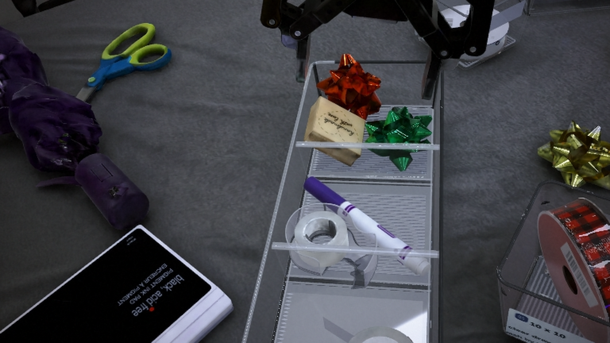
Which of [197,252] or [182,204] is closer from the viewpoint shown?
[197,252]

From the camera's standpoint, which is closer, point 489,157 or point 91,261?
point 91,261

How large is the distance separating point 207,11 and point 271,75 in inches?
6.94

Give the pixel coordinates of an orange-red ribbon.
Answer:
(357, 98)

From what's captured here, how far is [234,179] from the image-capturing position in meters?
0.595

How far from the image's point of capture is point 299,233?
0.509 metres

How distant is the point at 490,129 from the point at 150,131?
1.141ft

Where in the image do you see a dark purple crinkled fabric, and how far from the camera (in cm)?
(55,125), 60.2 cm

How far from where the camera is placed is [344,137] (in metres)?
0.575

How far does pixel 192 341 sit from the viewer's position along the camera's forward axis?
470 millimetres

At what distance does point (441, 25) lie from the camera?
431mm

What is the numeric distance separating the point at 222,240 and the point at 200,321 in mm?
84

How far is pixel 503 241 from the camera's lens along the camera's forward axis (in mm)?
508

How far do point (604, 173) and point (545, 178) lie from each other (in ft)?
0.158

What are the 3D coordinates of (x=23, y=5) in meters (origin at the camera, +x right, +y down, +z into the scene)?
(-0.526, -0.311, 1.171)

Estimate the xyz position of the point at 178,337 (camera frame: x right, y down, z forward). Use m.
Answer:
(-0.094, 0.124, 0.467)

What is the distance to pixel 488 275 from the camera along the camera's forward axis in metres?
0.490

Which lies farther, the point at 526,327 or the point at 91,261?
the point at 91,261

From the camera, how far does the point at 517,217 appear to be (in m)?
0.525
